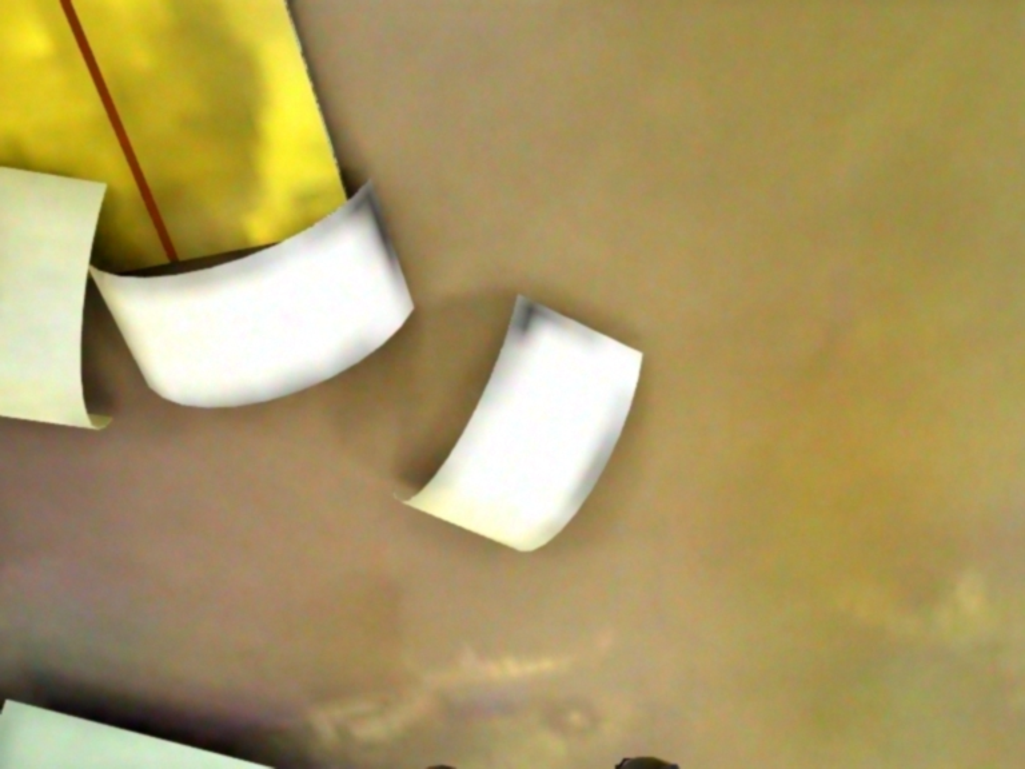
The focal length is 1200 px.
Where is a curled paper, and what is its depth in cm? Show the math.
Location: (218, 317)
Edges: (129, 347), (398, 264)
Apparent size = √((398 − 129)² + (347 − 264)²) = 282 px
Real size ≈ 3.4 cm
Distance = focal length × real size ÷ apparent size = 1200 × 3.4 ÷ 282 = 14.5 cm
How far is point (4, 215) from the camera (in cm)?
13.6
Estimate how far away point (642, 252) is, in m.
0.150
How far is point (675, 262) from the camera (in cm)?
15.0
